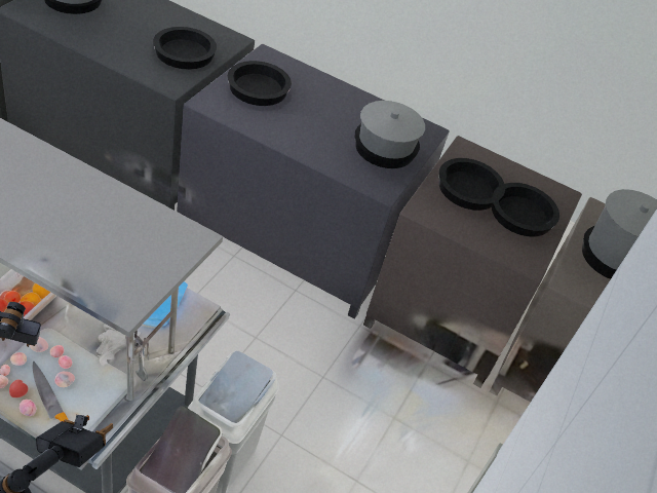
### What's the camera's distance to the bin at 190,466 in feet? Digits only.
9.3

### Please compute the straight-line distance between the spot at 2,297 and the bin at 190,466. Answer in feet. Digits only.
3.0

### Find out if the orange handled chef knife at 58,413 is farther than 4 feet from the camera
Yes.

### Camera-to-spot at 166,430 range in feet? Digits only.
9.5

